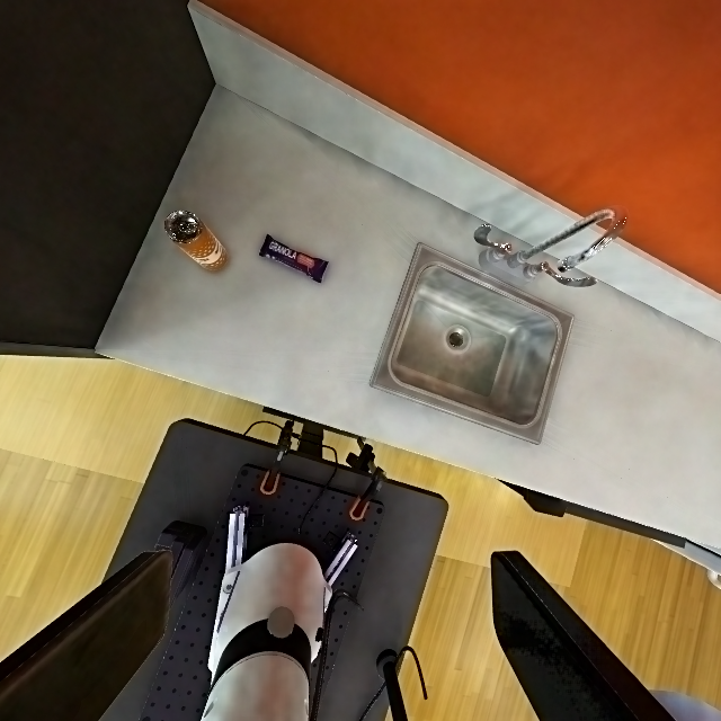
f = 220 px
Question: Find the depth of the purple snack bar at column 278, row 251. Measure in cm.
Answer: 46.4 centimetres.

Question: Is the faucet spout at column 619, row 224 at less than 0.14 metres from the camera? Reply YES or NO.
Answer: NO.

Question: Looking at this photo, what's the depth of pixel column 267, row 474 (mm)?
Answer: 422 millimetres.

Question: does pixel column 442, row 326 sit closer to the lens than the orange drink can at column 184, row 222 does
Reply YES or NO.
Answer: NO.

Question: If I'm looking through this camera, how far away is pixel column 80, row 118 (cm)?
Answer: 29.7 centimetres.

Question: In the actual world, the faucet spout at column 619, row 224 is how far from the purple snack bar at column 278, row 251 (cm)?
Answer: 56.9 centimetres.

